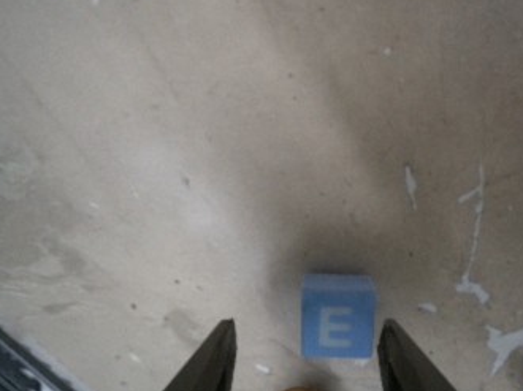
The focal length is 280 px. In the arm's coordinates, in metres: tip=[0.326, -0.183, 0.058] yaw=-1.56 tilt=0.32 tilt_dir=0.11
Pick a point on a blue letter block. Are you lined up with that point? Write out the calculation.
Blue letter block: pixel (349, 322)
Going straight down, the gripper lands at: (307, 318)
Gap right in the image ≈ 0.016 m
Gap up in the image ≈ -0.001 m
Image right, in the arm's axes = (cos(yaw), sin(yaw)) = (cos(-1.56), sin(-1.56)) = (0.011, -1.000)
Image up, in the arm's axes = (-sin(yaw), cos(yaw)) = (1.000, 0.011)
Move = gap right × image right + gap up × image up = 0.016 × (0.011, -1.000) + (-0.001) × (1.000, 0.011) = (-0.001, -0.016) m
Target = tip + move = (0.326, -0.183) + (-0.001, -0.016) = (0.325, -0.199) m
Length of the move = √((-0.001)² + (-0.016)²) = 0.016 m
Lined up (within 0.02 m)? 0.016 < 0.02, so yes
